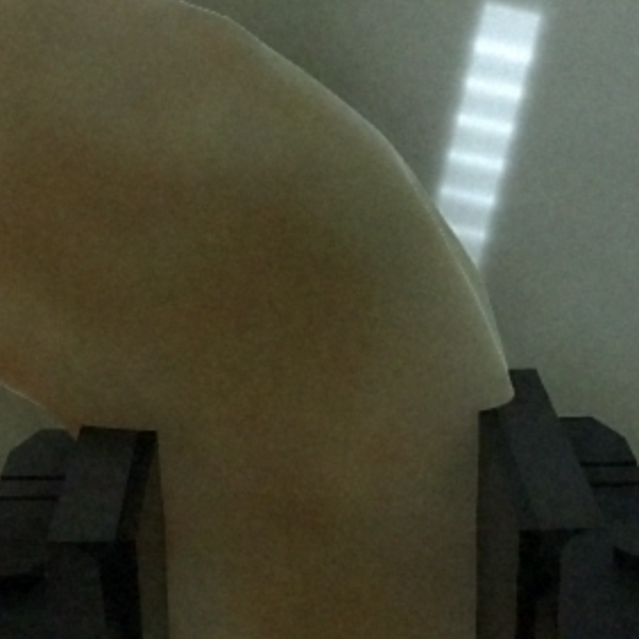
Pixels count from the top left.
Input: Measure the straight-line distance from the surface at (214, 445) to the surface at (592, 220).
Output: 57 millimeters.
Input: Distance, the surface at (114, 78) to the surface at (229, 384)?
Output: 26 millimeters.
Input: What is the depth value of the surface at (114, 78)?
Output: 132 millimeters.
Input: Compare the depth of the surface at (57, 220) and the surface at (565, 94); which is closer to the camera?
Output: The surface at (57, 220).
Input: what depth is the surface at (214, 445) at
Output: 139 millimeters.
